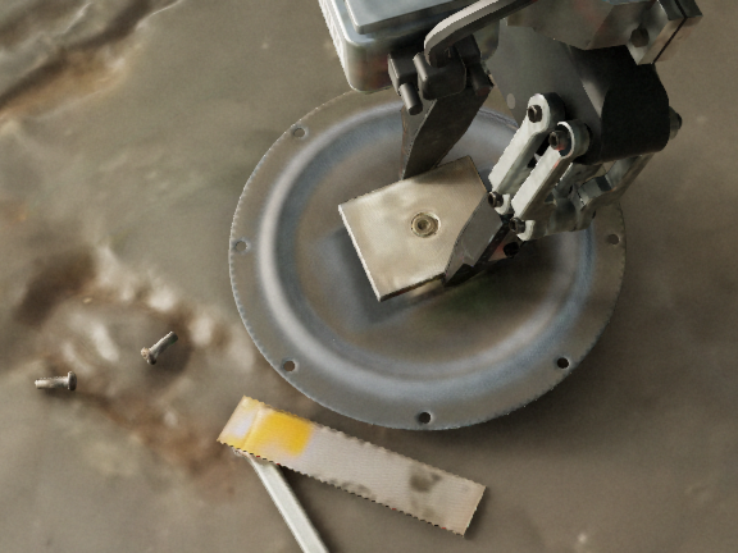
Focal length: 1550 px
### depth from camera for the surface at (9,353)
57 cm.

### Who's closer to the camera, the surface at (709,438) or the surface at (631,90)?
The surface at (631,90) is closer to the camera.

### The surface at (308,375) is less than 24 cm from camera, true?
No.

### How far apart are the surface at (715,115) and the surface at (573,551) in real space, point to point?
Just about 20 cm.

### What's the depth to the surface at (305,5)?
Approximately 67 cm.

### If I'm looking through this camera, how far away is the surface at (573,551)?
50 cm.

### How far away from the viewer does the surface at (715,115) sit?
Depth: 62 cm.

